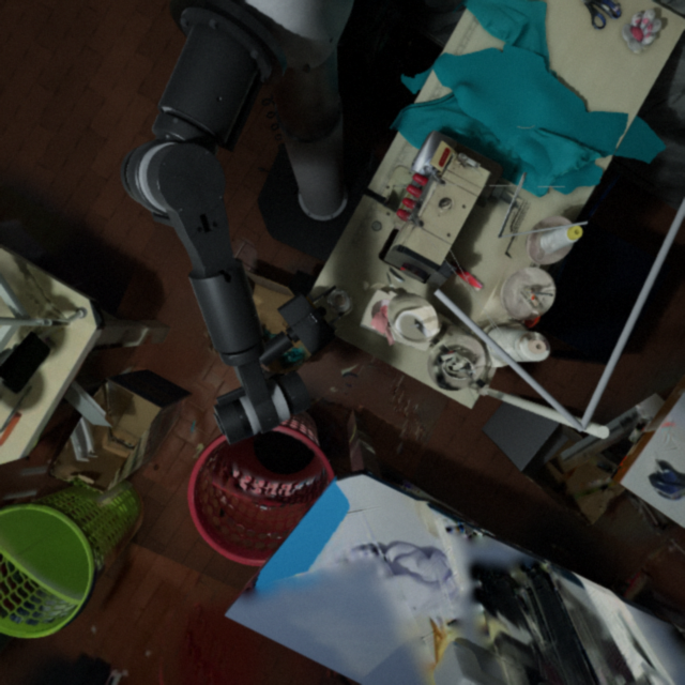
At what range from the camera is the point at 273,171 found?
204.2 centimetres

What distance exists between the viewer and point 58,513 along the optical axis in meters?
1.561

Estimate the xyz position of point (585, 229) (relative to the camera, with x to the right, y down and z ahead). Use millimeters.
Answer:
(842, -390, 1631)

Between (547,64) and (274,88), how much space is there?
768 mm

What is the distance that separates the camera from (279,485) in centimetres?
185.0

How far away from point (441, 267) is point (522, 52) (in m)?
0.667

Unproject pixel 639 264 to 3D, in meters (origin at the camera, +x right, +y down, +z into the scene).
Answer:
(1.028, -0.269, 1.633)

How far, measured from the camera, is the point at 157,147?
2.111 feet

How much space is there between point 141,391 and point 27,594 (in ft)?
2.714

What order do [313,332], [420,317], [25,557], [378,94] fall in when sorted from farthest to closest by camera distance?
1. [378,94]
2. [25,557]
3. [313,332]
4. [420,317]

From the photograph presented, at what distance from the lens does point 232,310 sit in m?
0.702

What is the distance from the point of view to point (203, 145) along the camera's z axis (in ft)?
2.204

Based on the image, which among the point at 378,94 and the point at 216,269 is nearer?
the point at 216,269

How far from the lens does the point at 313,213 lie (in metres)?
2.029

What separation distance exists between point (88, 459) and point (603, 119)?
7.052 feet

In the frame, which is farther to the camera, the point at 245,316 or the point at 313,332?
the point at 313,332

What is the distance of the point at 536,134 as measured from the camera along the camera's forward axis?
1.265 m
